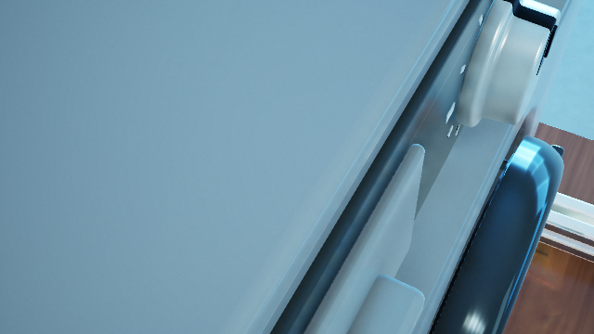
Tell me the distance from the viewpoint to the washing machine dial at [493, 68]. About 204 millimeters.
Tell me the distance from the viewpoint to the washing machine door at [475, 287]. About 272 millimeters.
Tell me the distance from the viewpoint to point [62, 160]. About 134 millimeters.
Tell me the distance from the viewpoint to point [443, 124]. About 206 millimeters.
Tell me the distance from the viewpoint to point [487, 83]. About 207 millimeters.
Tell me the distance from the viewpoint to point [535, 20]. About 203 millimeters.
